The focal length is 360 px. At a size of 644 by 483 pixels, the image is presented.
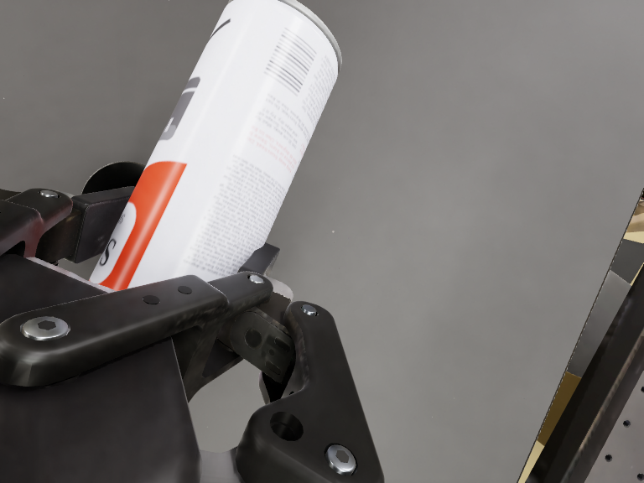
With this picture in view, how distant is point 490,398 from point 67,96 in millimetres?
393

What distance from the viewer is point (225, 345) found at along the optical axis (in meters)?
0.109

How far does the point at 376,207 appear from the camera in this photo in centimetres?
28.1

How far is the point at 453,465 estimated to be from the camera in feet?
0.909

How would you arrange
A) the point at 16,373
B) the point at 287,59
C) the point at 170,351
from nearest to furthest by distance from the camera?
1. the point at 16,373
2. the point at 170,351
3. the point at 287,59

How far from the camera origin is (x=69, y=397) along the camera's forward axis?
0.053 meters

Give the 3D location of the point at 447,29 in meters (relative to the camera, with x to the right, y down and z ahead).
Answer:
(0.100, -0.169, 0.290)

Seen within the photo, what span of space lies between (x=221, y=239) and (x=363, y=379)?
0.644 feet

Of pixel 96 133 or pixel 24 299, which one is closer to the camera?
pixel 24 299

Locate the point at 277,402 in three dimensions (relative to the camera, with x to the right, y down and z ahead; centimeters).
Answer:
(-0.8, 2.8, 6.4)

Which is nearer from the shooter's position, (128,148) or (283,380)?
(283,380)

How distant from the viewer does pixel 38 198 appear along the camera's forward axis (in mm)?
101

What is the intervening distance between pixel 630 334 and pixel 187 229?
366mm

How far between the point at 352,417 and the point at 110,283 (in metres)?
0.090

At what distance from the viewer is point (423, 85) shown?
28.7cm

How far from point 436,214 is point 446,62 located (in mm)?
121

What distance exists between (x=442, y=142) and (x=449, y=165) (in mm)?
19

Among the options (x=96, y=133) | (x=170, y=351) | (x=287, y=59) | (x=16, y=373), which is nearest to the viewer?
(x=16, y=373)

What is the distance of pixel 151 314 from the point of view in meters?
0.067

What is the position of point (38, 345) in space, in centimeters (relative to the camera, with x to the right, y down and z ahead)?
(-4.0, 1.5, 5.1)

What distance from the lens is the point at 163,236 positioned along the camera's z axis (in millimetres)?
117

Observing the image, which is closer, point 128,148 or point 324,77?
point 324,77

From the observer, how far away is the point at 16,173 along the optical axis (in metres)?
0.266
